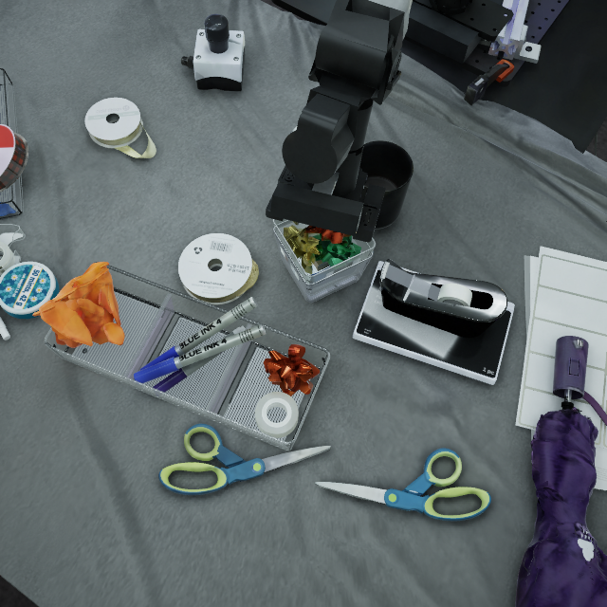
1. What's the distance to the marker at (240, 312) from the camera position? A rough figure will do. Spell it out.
eighty-five centimetres
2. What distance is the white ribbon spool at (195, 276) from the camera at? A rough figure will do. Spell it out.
ninety-two centimetres
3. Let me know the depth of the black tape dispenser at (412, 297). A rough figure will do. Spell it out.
eighty-seven centimetres
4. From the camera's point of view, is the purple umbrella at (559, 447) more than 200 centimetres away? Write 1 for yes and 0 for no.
0
